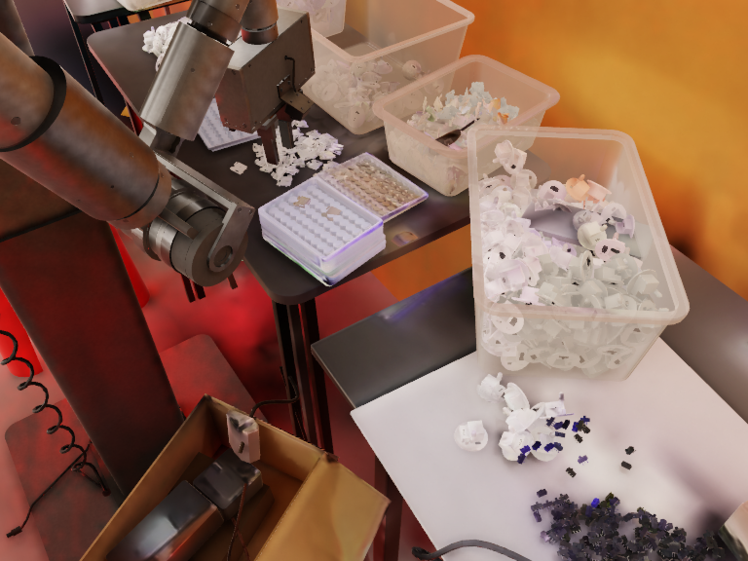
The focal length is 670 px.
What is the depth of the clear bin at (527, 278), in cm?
68.0
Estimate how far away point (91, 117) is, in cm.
51.3
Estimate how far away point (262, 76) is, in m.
0.775
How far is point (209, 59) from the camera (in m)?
0.666
